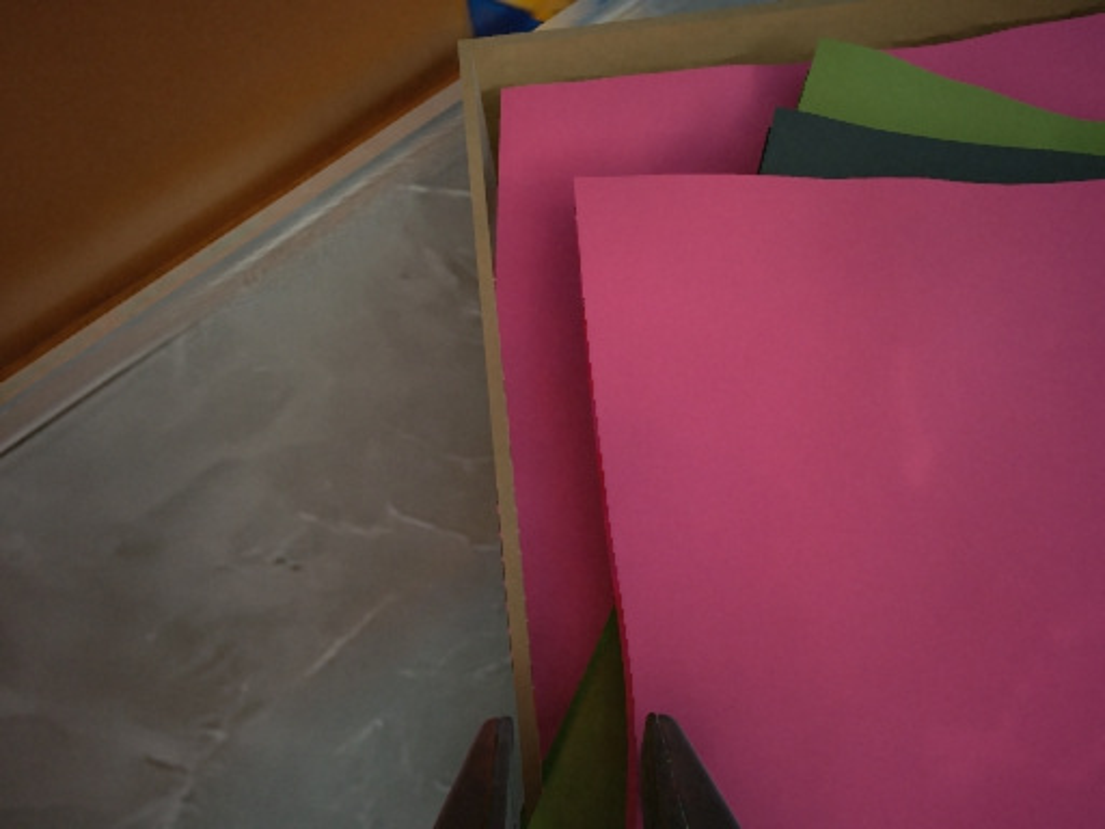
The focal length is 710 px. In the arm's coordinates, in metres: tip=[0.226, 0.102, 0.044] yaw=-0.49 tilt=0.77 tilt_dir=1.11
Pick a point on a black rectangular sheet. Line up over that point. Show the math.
Black rectangular sheet: pixel (870, 156)
Where the gripper would land: (581, 733)
Offset right in the picture: about 0.056 m
Offset up in the picture: about 0.099 m
Picture right, in the arm's axes = (cos(yaw), sin(yaw)) = (cos(-0.49), sin(-0.49)) = (0.882, -0.471)
Picture up, in the arm's axes = (-sin(yaw), cos(yaw)) = (0.471, 0.882)
Move = offset right * picture right + offset up * picture up = 0.056 * (0.882, -0.471) + 0.099 * (0.471, 0.882) = (0.096, 0.061) m
Target = tip + move = (0.226, 0.102) + (0.096, 0.061) = (0.322, 0.163) m
Distance to move = sqrt(0.096^2 + 0.061^2) = 0.114 m
Lined up to begin with (within 0.02 m)? 0.114 >= 0.02, so no
